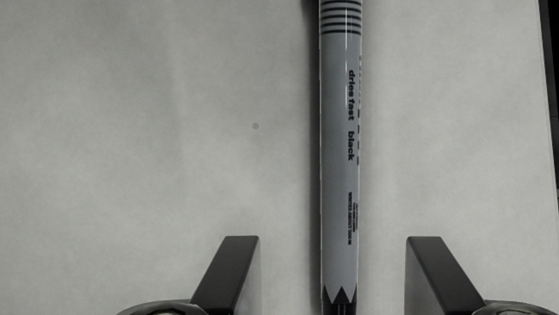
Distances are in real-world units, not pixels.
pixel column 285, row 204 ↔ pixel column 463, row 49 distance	6.3 cm.
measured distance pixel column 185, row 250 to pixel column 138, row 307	6.8 cm.
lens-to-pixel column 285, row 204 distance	15.3 cm.
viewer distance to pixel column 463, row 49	14.9 cm.
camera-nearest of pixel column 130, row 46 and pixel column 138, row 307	Pixel column 138, row 307.
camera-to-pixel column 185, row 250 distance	15.5 cm.
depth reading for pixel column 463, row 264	14.9 cm.
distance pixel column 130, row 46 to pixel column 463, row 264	10.7 cm.
